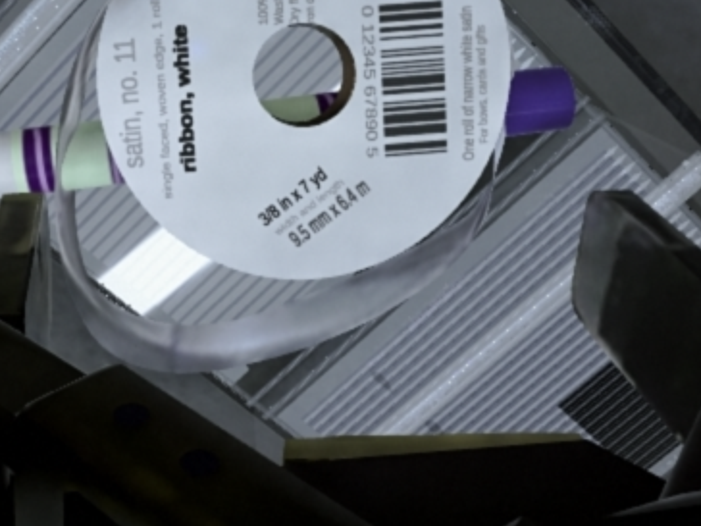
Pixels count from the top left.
Pixel column 128, row 498 lies at roughly 3.3in from the camera.
The distance of pixel column 128, row 180 from pixel column 208, row 130 is about 0.7in.
Depth comparison of pixel column 438, row 145 and pixel column 124, row 501: the farther is pixel column 438, row 145.
